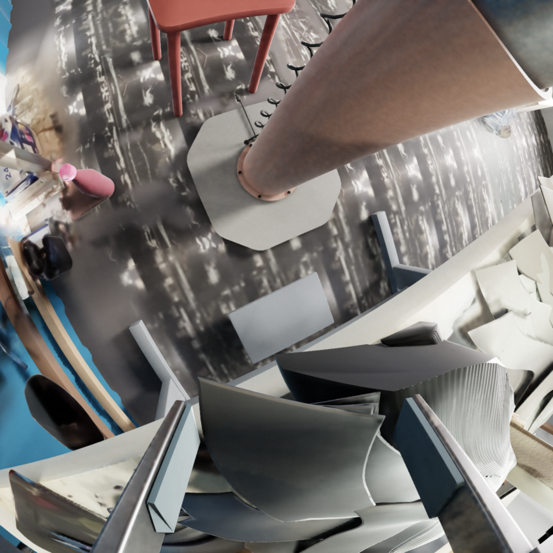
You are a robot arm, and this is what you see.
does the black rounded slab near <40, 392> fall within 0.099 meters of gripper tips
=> no
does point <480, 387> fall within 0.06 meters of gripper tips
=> no
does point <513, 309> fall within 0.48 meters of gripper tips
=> yes
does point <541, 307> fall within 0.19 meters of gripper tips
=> no
